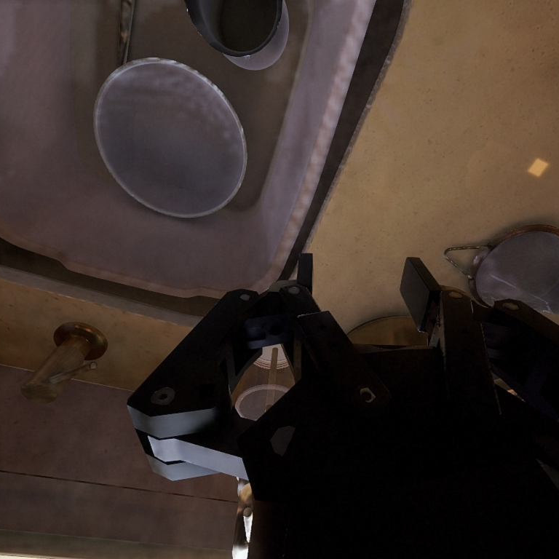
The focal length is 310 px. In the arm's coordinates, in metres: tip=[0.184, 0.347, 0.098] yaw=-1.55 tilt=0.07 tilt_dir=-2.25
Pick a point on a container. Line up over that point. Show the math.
Container: at (263, 54)
Spot straight below the gripper: (331, 202)
Gap right in the picture ≈ -0.064 m
Gap up in the picture ≈ 0.112 m
Picture right, in the arm's axes = (cos(yaw), sin(yaw)) = (cos(-1.55), sin(-1.55)) = (0.021, -1.000)
Picture up, in the arm's axes = (-sin(yaw), cos(yaw)) = (1.000, 0.021)
Move = gap right × picture right + gap up × picture up = -0.064 × (0.021, -1.000) + 0.112 × (1.000, 0.021) = (0.111, 0.066) m
Target = tip + move = (0.184, 0.347) + (0.111, 0.066) = (0.295, 0.413) m
Length of the move = √(0.111² + 0.066²) = 0.129 m
Lined up to begin with (within 0.02 m)? 0.129 ≥ 0.02, so no
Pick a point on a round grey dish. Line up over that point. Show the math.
Round grey dish: at (187, 150)
Spot straight below the gripper: (331, 202)
Gap right in the picture ≈ -0.164 m
Gap up in the picture ≈ 0.015 m
Picture right, in the arm's axes = (cos(yaw), sin(yaw)) = (cos(-1.55), sin(-1.55)) = (0.021, -1.000)
Picture up, in the arm's axes = (-sin(yaw), cos(yaw)) = (1.000, 0.021)
Move = gap right × picture right + gap up × picture up = -0.164 × (0.021, -1.000) + 0.015 × (1.000, 0.021) = (0.012, 0.164) m
Target = tip + move = (0.184, 0.347) + (0.012, 0.164) = (0.196, 0.511) m
Length of the move = √(0.012² + 0.164²) = 0.164 m
Lined up to begin with (within 0.02 m)? 0.164 ≥ 0.02, so no
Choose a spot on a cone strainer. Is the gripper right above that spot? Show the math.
Cone strainer: at (541, 274)
Spot straight below the gripper: (331, 202)
Gap right in the picture ≈ 0.179 m
Gap up in the picture ≈ -0.045 m
Picture right, in the arm's axes = (cos(yaw), sin(yaw)) = (cos(-1.55), sin(-1.55)) = (0.021, -1.000)
Picture up, in the arm's axes = (-sin(yaw), cos(yaw)) = (1.000, 0.021)
Move = gap right × picture right + gap up × picture up = 0.179 × (0.021, -1.000) + (-0.045) × (1.000, 0.021) = (-0.041, -0.180) m
Target = tip + move = (0.184, 0.347) + (-0.041, -0.180) = (0.143, 0.167) m
Length of the move = √((-0.041)² + (-0.180)²) = 0.185 m
Lined up (within 0.02 m)? 0.185 ≥ 0.02, so no
